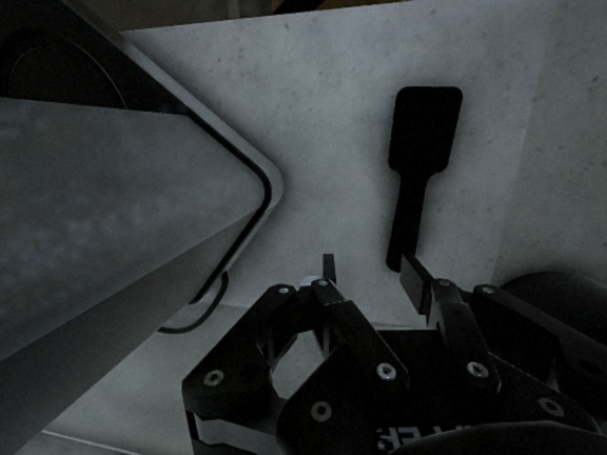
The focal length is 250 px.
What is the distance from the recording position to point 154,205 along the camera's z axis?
4.50 inches

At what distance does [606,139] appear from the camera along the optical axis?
0.501 feet

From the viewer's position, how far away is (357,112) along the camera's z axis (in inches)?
7.76

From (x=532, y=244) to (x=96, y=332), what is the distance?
28.9cm

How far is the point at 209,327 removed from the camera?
1.092ft

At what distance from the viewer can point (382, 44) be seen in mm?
177

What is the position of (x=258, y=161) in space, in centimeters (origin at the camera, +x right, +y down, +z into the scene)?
(-3.3, -5.2, 20.5)

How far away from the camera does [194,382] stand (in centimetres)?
7.3

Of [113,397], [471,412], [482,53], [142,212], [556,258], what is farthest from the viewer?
[113,397]

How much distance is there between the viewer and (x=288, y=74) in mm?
204

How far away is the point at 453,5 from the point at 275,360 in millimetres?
239

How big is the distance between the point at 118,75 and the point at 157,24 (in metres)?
0.256

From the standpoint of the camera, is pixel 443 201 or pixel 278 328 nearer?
pixel 278 328

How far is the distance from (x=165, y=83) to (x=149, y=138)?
86 mm

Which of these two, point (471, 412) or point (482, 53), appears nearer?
point (471, 412)

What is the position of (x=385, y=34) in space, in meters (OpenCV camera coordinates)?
(0.061, -0.139, 0.175)

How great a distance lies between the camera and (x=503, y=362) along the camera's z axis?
0.242ft
